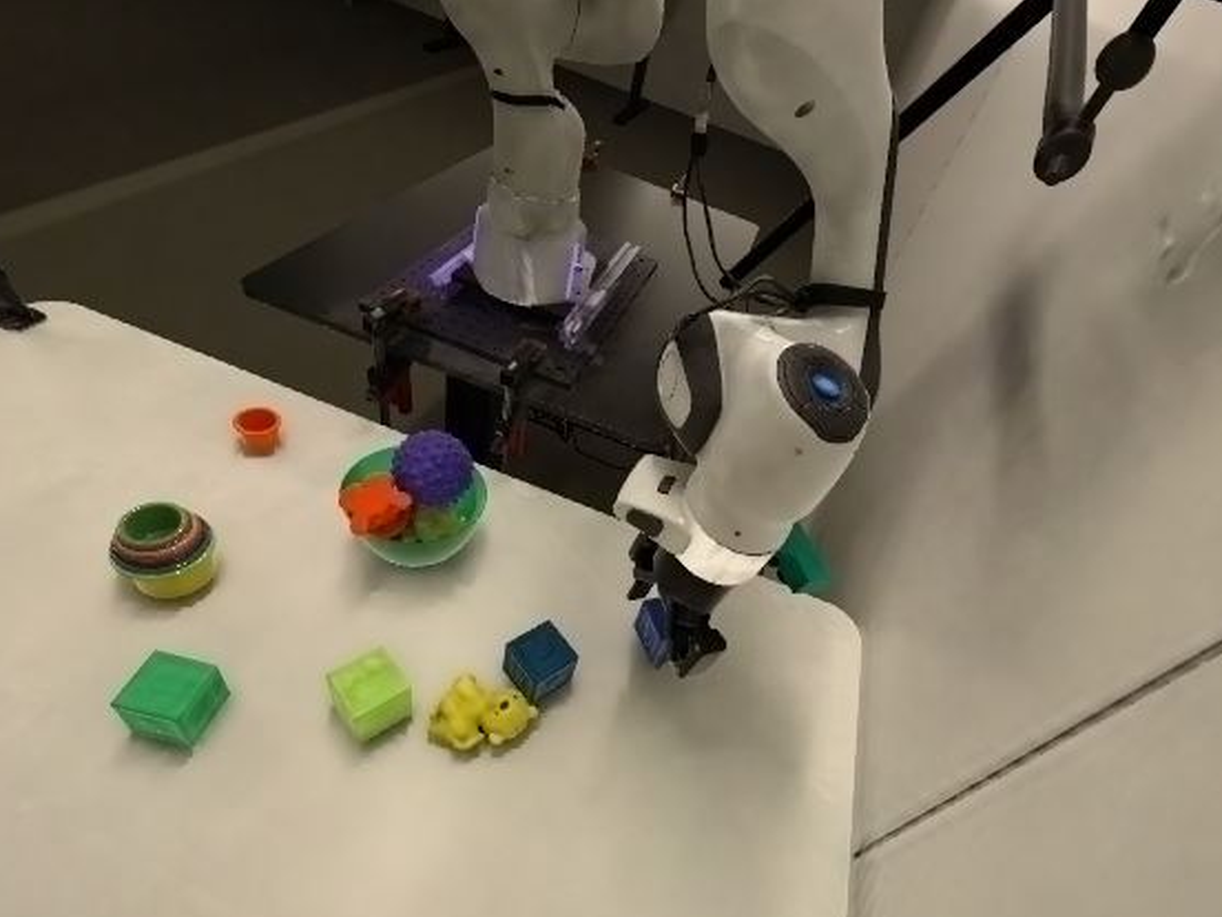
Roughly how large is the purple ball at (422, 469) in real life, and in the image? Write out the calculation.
Real size ≈ 8.1 cm
Edge pixels: (391, 469), (473, 469)
Apparent size = 473 - 391 = 82 px
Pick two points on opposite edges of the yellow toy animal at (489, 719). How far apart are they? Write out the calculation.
Real size ≈ 8.1 cm
Edge pixels: (440, 697), (517, 733)
Apparent size = √((517 - 440)² + (733 - 697)²) = 85 px
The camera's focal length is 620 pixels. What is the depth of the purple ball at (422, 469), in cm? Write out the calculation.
Depth = focal length · real size / apparent size = 620 · 8.1 / 82 = 61.2 cm
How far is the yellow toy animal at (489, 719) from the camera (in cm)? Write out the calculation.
Depth = focal length · real size / apparent size = 620 · 8.1 / 85 = 59.1 cm
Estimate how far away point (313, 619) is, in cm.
64.6
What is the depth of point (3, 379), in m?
0.74
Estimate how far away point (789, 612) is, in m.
0.82
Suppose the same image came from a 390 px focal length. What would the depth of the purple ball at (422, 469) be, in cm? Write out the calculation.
Depth = focal length · real size / apparent size = 390 · 8.1 / 82 = 38.5 cm
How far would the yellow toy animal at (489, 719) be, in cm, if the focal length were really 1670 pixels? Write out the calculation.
Depth = focal length · real size / apparent size = 1670 · 8.1 / 85 = 159.1 cm
